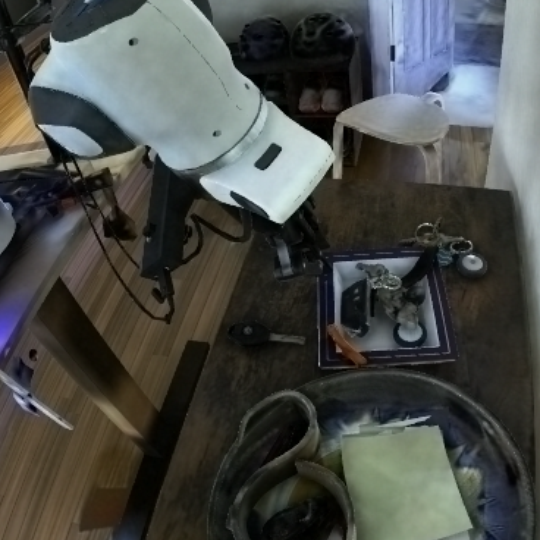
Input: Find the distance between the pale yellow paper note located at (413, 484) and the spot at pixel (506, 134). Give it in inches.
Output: 24.9 in.
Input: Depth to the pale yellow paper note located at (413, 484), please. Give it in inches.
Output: 14.9 in.
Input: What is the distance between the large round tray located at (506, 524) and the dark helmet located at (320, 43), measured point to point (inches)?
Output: 66.5 in.
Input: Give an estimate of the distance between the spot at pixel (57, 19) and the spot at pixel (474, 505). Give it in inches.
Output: 19.0 in.
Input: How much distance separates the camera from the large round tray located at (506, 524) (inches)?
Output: 13.1 in.
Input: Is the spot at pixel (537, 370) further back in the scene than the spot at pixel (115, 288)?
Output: No.
